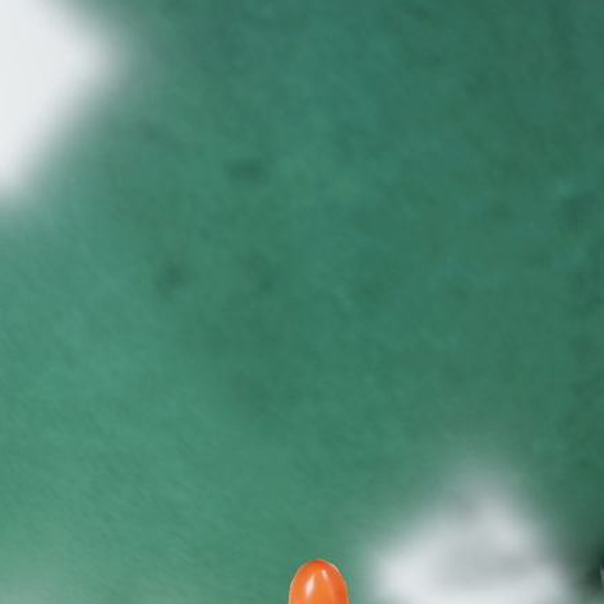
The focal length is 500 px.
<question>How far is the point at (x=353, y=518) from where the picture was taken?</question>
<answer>Its depth is about 15.0 cm.</answer>
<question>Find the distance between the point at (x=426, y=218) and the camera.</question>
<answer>It's about 12.2 cm away.</answer>
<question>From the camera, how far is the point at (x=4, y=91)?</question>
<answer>It's 12.2 cm away.</answer>
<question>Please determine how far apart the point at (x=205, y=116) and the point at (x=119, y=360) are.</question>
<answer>It's about 7.4 cm.</answer>
